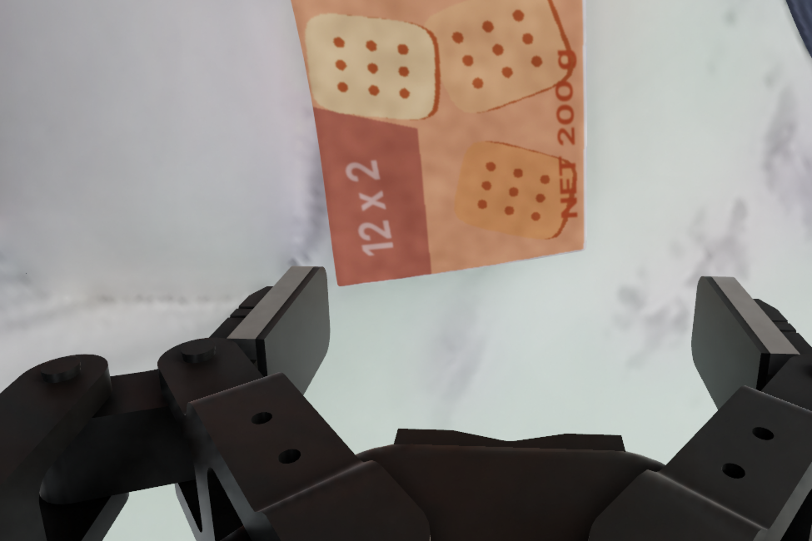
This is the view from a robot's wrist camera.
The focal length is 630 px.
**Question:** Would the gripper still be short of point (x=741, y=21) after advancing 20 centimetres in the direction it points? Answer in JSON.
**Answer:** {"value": false}

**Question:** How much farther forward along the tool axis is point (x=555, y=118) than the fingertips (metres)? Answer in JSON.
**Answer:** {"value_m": 0.051}

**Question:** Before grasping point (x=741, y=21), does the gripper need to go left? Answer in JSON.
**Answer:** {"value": false}

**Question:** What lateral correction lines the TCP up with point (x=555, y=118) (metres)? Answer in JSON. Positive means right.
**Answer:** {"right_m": 0.013}

